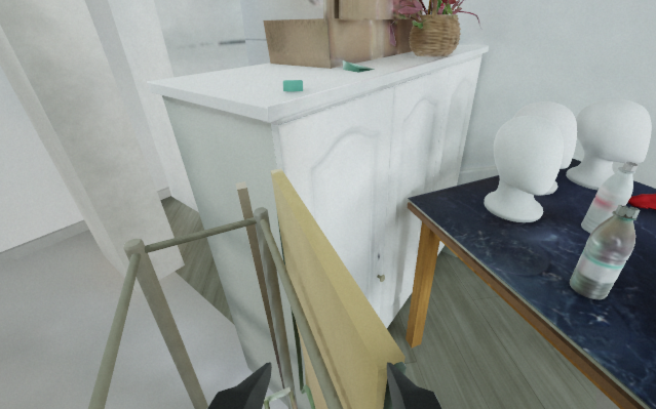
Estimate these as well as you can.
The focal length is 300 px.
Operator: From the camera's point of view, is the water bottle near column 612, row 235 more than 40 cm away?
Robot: yep
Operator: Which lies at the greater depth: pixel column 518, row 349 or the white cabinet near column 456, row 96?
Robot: pixel column 518, row 349
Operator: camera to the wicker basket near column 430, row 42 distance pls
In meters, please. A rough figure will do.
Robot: approximately 0.84 m
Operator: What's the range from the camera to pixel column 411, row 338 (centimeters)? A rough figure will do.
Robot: approximately 131 cm
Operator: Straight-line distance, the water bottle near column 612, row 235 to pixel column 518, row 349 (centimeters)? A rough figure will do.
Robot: approximately 99 cm
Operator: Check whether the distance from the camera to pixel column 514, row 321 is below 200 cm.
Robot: yep
